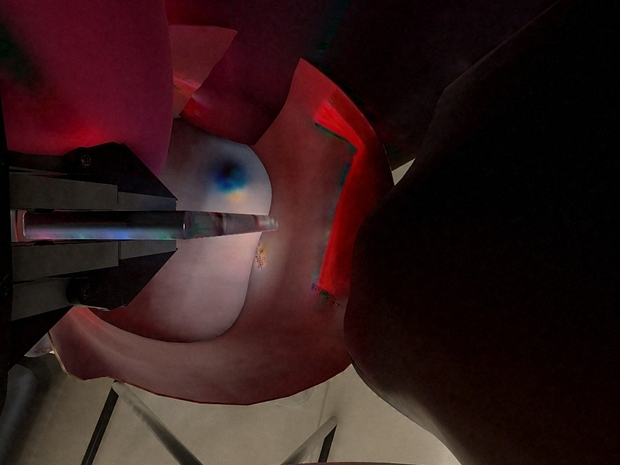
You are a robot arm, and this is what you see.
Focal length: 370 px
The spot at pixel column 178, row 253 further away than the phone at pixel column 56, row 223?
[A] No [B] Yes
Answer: [B]
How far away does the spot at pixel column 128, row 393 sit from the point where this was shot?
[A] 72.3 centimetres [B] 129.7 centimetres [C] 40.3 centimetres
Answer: [A]
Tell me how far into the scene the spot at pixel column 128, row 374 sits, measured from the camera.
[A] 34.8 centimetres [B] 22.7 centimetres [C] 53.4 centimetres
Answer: [B]
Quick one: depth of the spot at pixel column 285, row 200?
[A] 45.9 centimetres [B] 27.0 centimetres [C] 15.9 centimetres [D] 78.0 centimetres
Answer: [A]
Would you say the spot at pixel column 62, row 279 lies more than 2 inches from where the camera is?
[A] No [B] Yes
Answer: [B]
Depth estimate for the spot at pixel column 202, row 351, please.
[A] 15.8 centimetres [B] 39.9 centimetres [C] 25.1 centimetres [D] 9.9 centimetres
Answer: [B]
